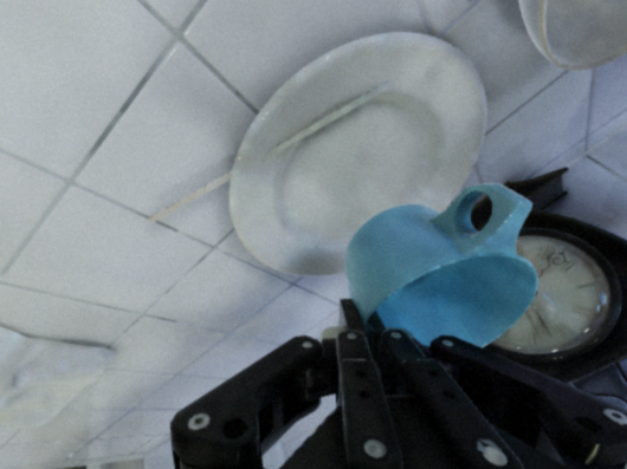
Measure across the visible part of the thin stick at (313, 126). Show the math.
Real size ≈ 9.1 cm
Endpoints: (263, 156), (390, 83)
Size in pixels = sqrt((390 - 263)^2 + (156 - 83)^2) = 146 px
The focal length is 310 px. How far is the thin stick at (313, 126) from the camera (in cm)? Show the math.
Depth = focal length * real size / size in pixels = 310 * 9.1 / 146 = 19.3 cm
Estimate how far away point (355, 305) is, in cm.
15.8
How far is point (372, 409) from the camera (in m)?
0.08
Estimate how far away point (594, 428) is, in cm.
8.1
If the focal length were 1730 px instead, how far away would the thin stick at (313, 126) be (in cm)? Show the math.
Depth = focal length * real size / size in pixels = 1730 * 9.1 / 146 = 107.8 cm
